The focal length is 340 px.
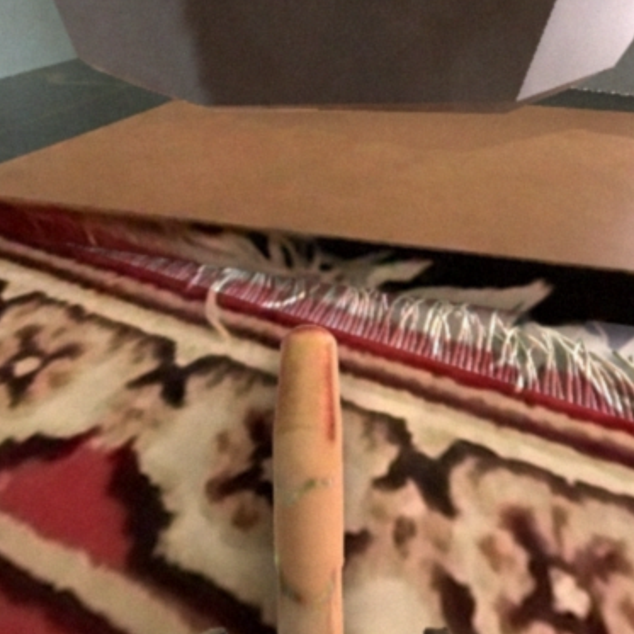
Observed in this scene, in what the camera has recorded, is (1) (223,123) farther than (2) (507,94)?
Yes

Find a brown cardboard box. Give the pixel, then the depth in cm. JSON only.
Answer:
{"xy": [619, 211], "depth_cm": 22.2}

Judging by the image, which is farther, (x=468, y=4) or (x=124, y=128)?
(x=124, y=128)

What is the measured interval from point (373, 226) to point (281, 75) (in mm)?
189

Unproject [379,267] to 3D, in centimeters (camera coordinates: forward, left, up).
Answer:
(20.0, -3.5, 2.0)

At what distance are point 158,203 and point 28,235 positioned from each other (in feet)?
0.337

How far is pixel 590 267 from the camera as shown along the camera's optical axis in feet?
0.583

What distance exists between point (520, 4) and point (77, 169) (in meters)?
0.310

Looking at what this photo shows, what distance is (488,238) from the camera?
19.5 centimetres

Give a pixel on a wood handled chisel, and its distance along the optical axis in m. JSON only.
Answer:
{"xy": [317, 609], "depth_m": 0.076}

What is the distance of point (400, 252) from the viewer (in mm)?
192

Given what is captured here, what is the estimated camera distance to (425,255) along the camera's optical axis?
0.190 meters

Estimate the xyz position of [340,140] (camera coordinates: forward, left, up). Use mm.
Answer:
(308, -19, 129)

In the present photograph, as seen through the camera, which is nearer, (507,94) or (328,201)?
(507,94)

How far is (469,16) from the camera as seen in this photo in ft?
0.061

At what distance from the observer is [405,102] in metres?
0.021

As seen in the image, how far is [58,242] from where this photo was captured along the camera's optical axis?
241 mm

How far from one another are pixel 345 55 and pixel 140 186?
10.19 inches

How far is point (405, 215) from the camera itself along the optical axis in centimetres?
21.4
